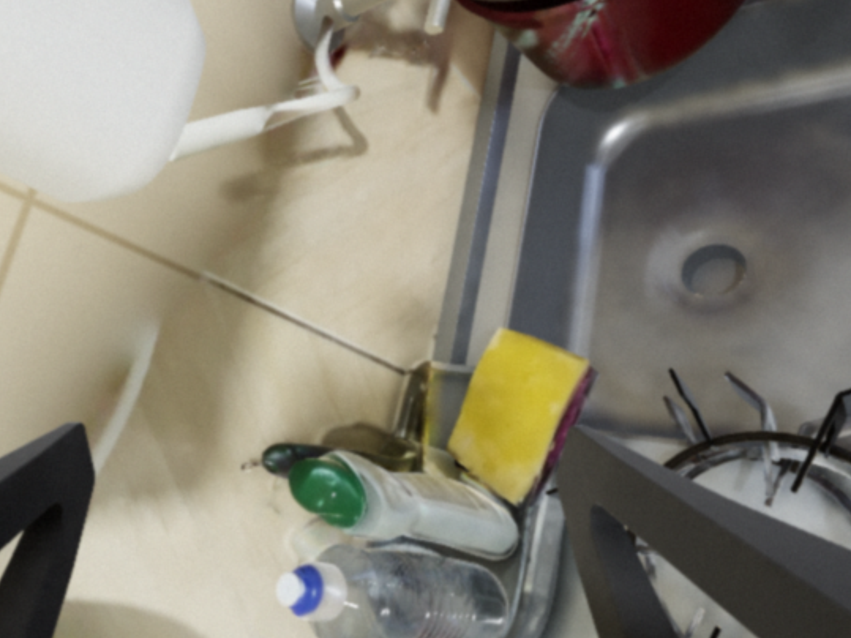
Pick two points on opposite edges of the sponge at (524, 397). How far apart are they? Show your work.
True size ~ 12.2 cm
Edges: (486, 484), (550, 342)
Size in pixels = sqrt((550 - 486)**2 + (484 - 342)**2) = 156 px
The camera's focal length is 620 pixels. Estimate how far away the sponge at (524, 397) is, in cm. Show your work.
Distance from the camera = focal length * true size / size in pixels = 620 * 12.2 / 156 = 48.5 cm
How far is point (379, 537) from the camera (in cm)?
36.5
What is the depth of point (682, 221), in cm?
63.8
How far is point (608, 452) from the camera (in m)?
0.10
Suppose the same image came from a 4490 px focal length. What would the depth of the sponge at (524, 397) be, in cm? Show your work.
Distance from the camera = focal length * true size / size in pixels = 4490 * 12.2 / 156 = 351.1 cm
